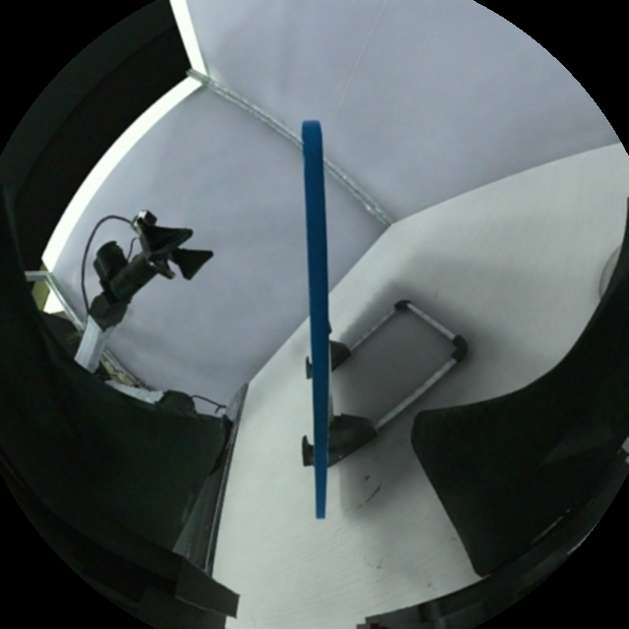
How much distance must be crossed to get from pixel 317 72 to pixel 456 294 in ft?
1.911

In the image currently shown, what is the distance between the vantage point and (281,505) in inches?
7.40

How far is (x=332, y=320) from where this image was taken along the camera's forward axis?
20.05 inches

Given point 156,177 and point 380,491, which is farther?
point 156,177

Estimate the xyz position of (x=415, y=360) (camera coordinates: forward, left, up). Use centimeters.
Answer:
(21.1, -9.4, -4.3)

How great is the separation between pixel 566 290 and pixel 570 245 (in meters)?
0.054

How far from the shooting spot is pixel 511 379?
113 millimetres

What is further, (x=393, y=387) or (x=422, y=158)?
(x=422, y=158)

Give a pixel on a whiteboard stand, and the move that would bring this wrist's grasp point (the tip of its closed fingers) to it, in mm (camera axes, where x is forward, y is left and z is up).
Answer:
(353,433), offset (76, -29, -51)

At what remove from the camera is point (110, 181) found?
1.999 feet

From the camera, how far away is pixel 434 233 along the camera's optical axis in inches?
15.17

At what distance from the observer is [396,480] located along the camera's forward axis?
13.0cm

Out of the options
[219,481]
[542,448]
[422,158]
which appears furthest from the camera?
[422,158]

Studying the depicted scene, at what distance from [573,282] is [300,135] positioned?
0.864 meters

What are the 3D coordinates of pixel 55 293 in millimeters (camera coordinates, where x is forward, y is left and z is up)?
(596, 1088, 89)

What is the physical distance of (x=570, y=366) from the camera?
2.7cm

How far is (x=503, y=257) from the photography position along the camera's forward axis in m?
0.189

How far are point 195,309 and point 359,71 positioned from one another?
0.807 meters
